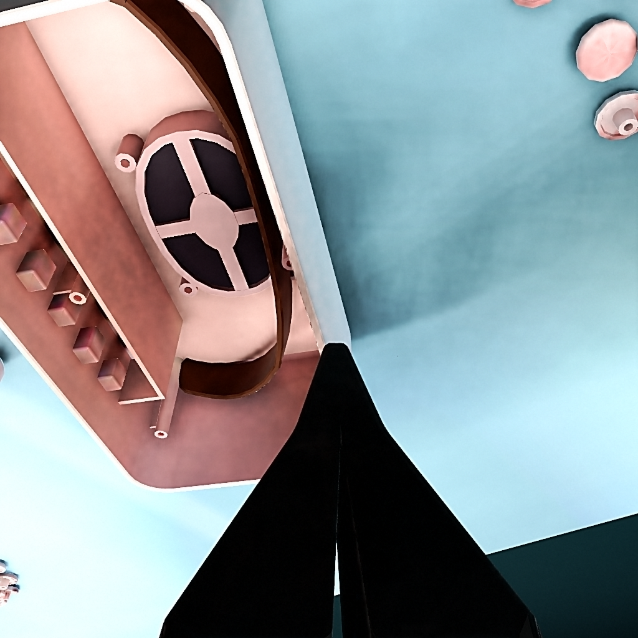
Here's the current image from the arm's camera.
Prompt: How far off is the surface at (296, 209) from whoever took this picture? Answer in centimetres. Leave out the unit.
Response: 16.5

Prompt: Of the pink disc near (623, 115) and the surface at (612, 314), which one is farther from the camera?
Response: surface at (612, 314)

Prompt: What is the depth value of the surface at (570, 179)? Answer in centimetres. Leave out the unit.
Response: 20.8

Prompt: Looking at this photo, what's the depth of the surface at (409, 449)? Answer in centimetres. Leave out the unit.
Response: 32.4

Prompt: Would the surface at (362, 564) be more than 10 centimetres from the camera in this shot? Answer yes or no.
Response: No.

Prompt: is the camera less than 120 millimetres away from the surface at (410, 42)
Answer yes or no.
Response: No.

